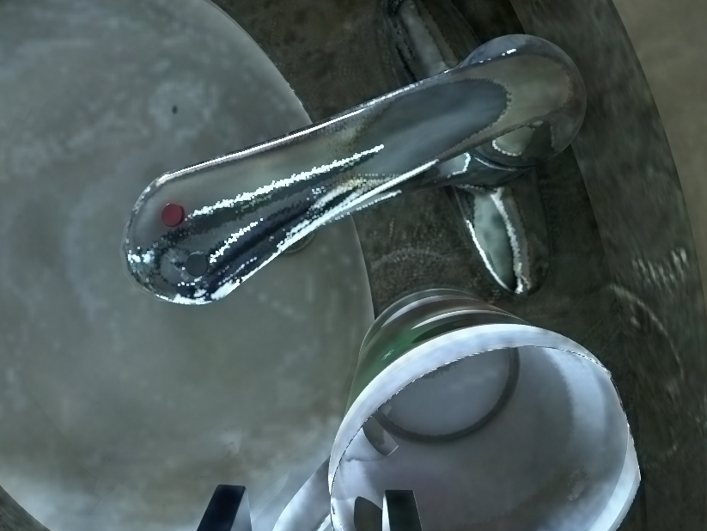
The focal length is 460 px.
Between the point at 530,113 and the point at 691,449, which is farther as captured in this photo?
the point at 691,449

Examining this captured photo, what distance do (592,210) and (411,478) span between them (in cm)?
14.9

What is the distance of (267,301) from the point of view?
1.174ft

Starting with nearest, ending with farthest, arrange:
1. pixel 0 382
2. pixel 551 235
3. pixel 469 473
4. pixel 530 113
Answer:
pixel 530 113 → pixel 469 473 → pixel 551 235 → pixel 0 382

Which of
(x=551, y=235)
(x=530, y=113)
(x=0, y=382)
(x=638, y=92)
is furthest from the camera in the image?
(x=0, y=382)

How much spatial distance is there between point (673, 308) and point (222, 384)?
321 mm

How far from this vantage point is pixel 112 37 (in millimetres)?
283

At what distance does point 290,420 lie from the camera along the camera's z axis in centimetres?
34.8

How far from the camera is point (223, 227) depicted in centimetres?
8.2

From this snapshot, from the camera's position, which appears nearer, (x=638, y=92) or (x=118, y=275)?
(x=638, y=92)

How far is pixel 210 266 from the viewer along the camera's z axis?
83 millimetres

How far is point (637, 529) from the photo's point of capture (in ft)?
0.74

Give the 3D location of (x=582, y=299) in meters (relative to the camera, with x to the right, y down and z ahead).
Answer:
(0.112, 0.016, 0.205)

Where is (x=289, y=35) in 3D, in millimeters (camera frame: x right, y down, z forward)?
(-29, -105, 190)

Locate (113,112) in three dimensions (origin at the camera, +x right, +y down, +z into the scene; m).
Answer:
(-0.191, -0.123, 0.317)

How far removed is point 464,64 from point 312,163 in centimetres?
7.3

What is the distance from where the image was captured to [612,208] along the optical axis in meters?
0.18

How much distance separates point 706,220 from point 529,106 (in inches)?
3.01

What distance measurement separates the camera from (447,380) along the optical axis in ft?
0.67

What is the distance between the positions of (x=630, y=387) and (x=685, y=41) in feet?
0.61

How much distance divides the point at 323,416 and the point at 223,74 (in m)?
0.27

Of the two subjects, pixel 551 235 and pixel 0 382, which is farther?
pixel 0 382

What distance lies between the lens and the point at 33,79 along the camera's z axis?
0.890 ft
